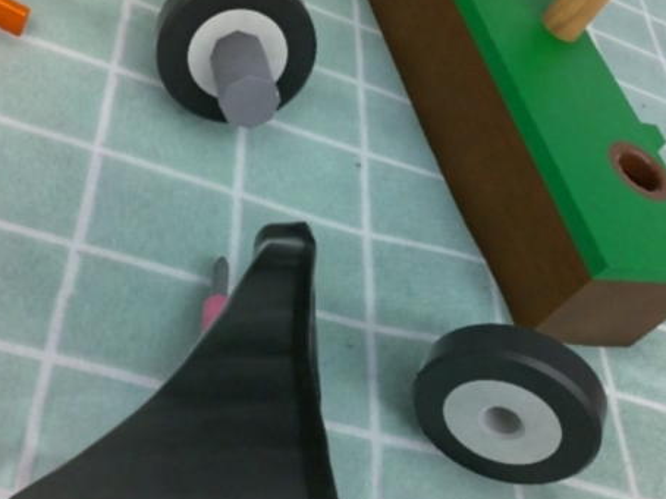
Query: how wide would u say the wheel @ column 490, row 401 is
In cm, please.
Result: My estimate is 5.0 centimeters.
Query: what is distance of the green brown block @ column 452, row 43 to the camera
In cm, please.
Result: The green brown block @ column 452, row 43 sits about 34.0 centimeters away.
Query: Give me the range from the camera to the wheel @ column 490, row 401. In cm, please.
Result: It's about 24.3 centimeters away.
